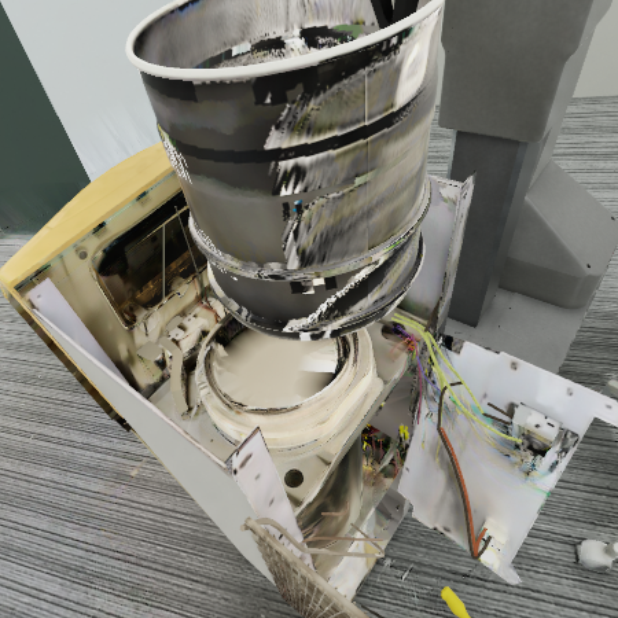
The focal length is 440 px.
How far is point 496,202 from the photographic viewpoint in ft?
2.74

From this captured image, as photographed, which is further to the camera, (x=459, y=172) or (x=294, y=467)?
(x=459, y=172)

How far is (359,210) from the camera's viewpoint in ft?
0.73

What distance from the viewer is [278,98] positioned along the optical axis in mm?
176

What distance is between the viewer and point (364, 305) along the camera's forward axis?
0.27 m

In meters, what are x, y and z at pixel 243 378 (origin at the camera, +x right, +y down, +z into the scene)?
(-0.076, 0.081, 0.501)

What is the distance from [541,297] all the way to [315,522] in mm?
812

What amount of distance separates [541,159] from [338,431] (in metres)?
0.84

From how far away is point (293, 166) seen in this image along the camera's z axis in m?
0.20

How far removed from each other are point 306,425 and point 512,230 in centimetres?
72.7

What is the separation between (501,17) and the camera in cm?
63.4

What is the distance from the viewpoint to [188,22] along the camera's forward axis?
0.26 metres

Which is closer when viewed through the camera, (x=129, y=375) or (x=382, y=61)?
(x=382, y=61)

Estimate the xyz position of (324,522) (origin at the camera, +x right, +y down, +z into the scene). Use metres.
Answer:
(0.021, 0.295, 0.598)

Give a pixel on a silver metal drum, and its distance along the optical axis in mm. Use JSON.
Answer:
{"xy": [346, 203], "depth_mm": 217}

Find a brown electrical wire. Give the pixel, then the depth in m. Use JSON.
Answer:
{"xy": [441, 431], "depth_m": 0.519}

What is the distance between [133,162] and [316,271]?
1.000 feet

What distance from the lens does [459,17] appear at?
2.171 ft

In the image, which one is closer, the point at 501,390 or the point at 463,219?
the point at 463,219
